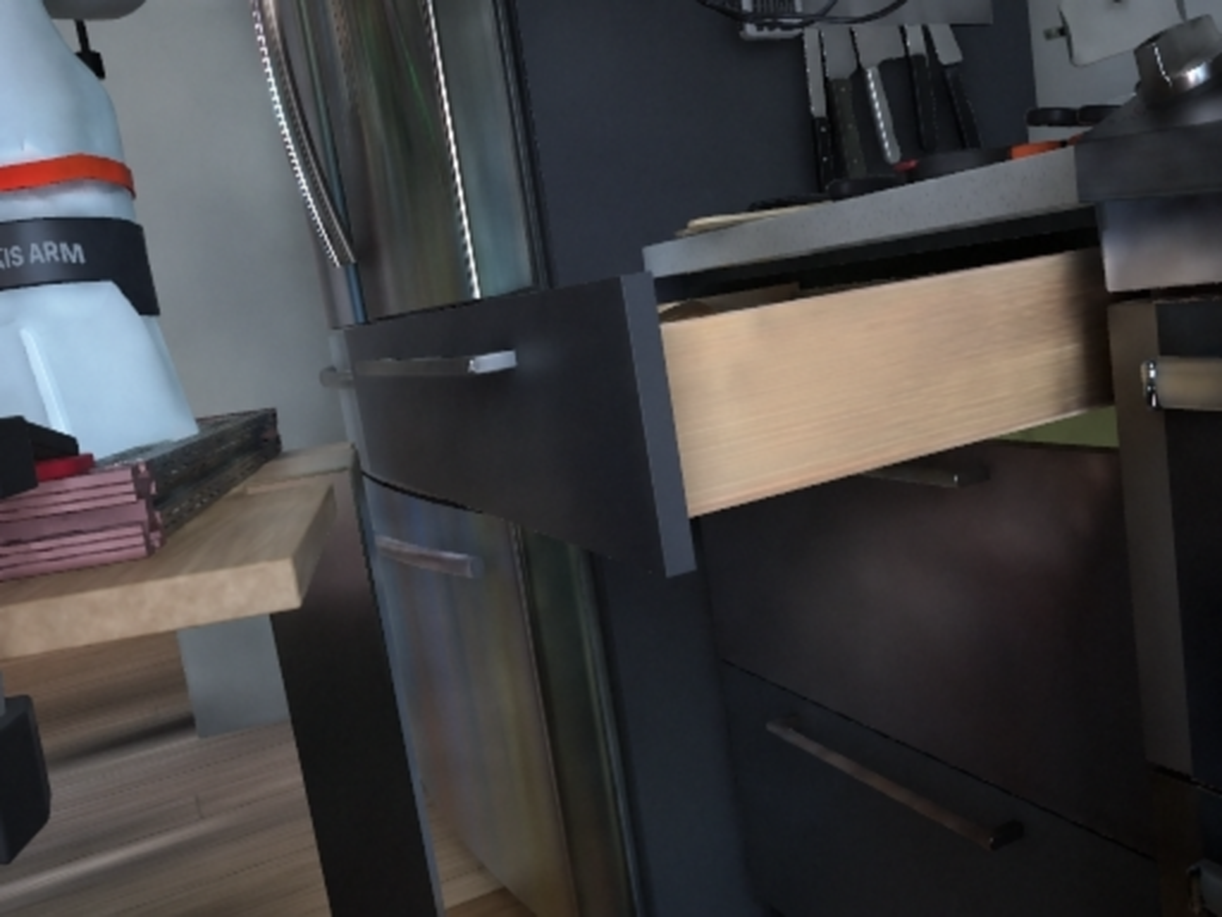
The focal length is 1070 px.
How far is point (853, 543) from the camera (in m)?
1.043
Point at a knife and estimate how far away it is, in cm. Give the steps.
Position in the image: (917, 48)
Endpoints: (912, 26), (929, 152)
Size in the image = √((929 − 912)² + (152 − 26)²) = 127 px
True size ≈ 16.2 cm
Depth = focal length × true size / size in the image = 1070 × 16.2 / 127 = 136.5 cm
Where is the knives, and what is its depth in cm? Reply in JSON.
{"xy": [836, 46], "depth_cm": 135.1}
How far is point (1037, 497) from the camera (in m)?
0.820
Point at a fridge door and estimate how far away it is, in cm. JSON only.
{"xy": [406, 127], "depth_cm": 127.5}
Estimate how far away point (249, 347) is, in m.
2.371
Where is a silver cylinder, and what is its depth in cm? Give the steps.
Position in the image: (1163, 72)
Endpoints: (1161, 31), (1194, 97)
Size in the image = √((1194 − 1161)² + (97 − 31)²) = 74 px
True size ≈ 4.0 cm
Depth = focal length × true size / size in the image = 1070 × 4.0 / 74 = 57.8 cm
